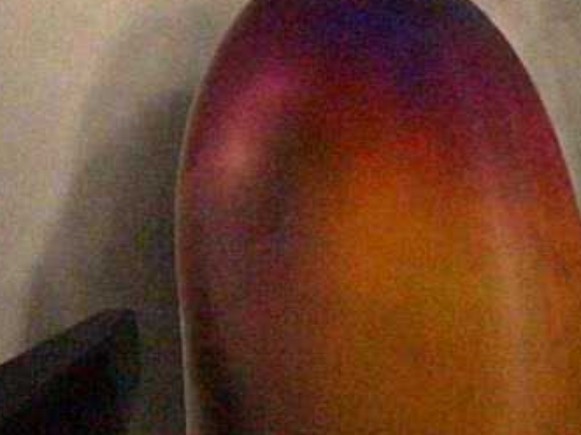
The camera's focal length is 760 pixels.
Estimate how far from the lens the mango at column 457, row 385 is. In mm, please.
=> 88
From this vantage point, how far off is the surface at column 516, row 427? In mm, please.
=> 87
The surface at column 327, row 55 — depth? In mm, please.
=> 106
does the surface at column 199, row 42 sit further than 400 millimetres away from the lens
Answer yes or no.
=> No.
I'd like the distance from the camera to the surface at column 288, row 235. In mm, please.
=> 97
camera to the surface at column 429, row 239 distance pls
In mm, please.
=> 94
